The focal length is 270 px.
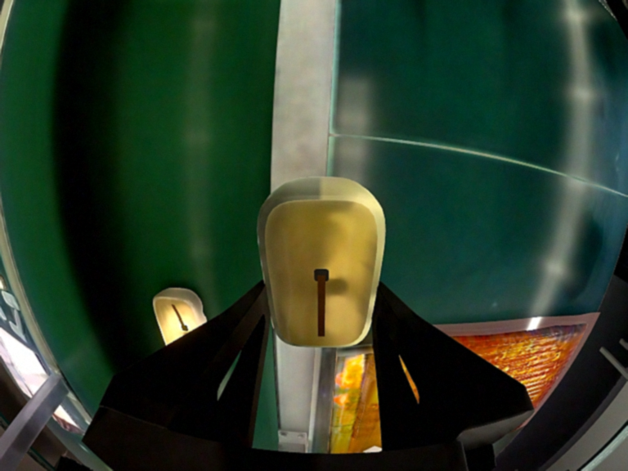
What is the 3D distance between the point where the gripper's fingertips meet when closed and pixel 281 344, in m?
0.141

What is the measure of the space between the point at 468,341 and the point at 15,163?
1.769 feet

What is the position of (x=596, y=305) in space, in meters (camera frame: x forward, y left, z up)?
(0.222, -0.383, -0.095)

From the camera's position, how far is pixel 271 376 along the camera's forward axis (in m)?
0.252

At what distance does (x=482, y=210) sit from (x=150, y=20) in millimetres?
309

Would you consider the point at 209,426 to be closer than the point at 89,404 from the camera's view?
Yes

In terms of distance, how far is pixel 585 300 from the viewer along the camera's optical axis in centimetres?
21.8

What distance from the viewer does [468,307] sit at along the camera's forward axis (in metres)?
0.217

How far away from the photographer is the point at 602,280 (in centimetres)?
20.9

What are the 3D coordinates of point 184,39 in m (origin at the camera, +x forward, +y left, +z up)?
(0.154, 0.098, 0.147)

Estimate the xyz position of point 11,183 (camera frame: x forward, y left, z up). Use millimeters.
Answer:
(189, 382, 65)

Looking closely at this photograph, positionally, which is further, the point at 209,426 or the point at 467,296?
the point at 467,296

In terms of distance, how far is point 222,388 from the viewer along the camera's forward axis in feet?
0.864

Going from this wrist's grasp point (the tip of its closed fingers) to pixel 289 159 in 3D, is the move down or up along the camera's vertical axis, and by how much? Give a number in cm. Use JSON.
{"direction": "up", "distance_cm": 7.5}

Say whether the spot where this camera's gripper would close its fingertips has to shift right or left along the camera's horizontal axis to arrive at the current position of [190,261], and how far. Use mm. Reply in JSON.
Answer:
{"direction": "left", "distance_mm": 105}

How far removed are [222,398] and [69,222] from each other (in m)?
0.260

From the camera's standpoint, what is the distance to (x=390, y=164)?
18.0cm

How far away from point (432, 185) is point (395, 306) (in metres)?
0.130

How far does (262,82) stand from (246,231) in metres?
0.110

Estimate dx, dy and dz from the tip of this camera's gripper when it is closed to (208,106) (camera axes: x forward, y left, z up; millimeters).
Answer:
(58, 79, 116)

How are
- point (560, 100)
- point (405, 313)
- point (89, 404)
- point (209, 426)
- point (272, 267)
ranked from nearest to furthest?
point (209, 426) → point (405, 313) → point (272, 267) → point (560, 100) → point (89, 404)

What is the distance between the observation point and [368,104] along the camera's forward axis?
0.548ft

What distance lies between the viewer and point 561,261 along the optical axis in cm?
20.1

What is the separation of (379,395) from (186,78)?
226 millimetres

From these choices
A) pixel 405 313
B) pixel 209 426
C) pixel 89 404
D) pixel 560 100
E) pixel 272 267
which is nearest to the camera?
pixel 209 426

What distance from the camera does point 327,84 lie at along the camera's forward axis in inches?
6.40

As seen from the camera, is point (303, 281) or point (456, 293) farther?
point (456, 293)
